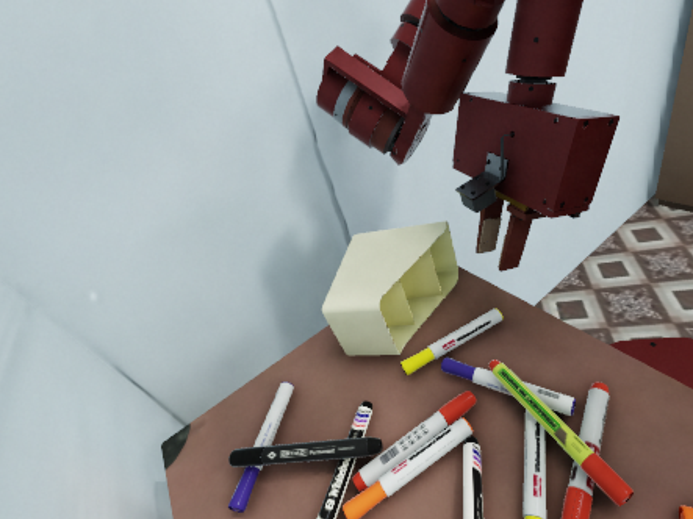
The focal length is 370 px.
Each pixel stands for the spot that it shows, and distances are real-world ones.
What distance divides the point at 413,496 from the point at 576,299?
1.27 m

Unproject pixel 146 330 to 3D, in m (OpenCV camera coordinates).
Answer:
(-0.316, 0.116, 0.642)

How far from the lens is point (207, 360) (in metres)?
0.72

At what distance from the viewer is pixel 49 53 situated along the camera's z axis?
48.2 centimetres

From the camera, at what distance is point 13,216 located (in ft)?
1.69

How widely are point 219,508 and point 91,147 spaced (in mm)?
466

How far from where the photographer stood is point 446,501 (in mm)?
291

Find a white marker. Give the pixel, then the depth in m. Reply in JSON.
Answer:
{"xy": [438, 347], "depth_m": 0.394}

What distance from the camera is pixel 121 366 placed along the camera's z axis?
25.22 inches

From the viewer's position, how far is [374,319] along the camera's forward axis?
15.36 inches

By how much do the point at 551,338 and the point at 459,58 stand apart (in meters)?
0.29

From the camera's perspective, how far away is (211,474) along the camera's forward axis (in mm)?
397

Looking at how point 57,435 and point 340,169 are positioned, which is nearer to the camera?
point 57,435

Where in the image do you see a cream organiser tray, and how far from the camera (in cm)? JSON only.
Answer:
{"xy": [387, 266], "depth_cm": 42.1}

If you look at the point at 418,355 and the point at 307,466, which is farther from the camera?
the point at 418,355

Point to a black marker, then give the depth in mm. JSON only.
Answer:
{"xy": [340, 479], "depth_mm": 324}

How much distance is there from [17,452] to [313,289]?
19.47 inches

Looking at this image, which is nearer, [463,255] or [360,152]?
[360,152]

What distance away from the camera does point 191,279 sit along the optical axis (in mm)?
651

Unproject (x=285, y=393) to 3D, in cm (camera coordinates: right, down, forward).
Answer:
(-6.5, 15.3, 42.7)
